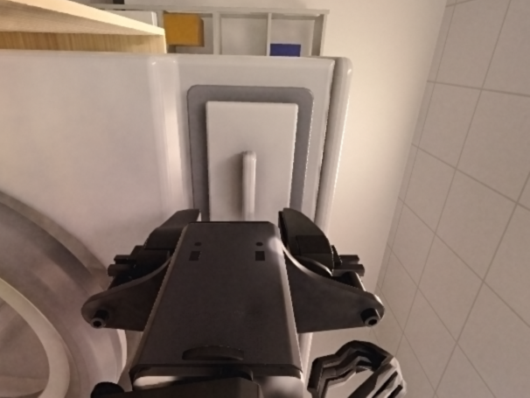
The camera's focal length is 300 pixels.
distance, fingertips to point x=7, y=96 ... 129mm
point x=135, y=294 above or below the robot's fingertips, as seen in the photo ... Below
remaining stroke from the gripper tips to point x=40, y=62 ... 8mm
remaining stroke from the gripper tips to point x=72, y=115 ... 8mm
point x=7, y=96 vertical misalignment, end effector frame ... Up by 64mm
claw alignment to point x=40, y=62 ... Left by 91mm; up by 79mm
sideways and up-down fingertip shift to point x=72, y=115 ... Left by 82mm; up by 55mm
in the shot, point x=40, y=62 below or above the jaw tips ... Above
